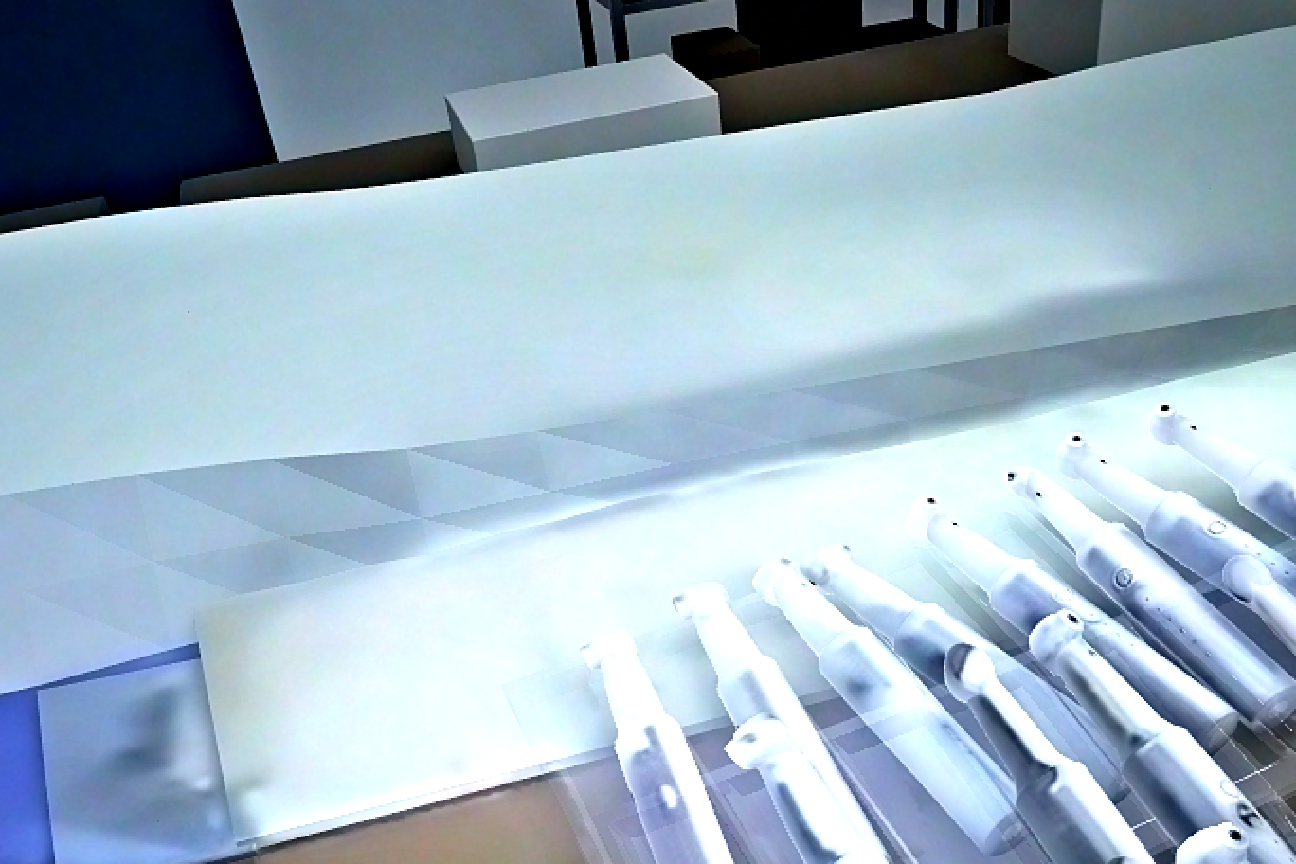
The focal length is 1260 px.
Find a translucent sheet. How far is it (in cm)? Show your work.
Position in the image: (120, 792)
Endpoints: (47, 798), (219, 755)
Apparent span = √((219 − 47)² + (798 − 755)²) = 177 px
Physical span ≈ 8.4 cm
Distance from the camera = focal length × physical span / apparent span = 1260 × 8.4 / 177 = 59.8 cm
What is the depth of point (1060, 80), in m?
1.186
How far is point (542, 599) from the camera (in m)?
0.703
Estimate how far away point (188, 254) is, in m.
1.044
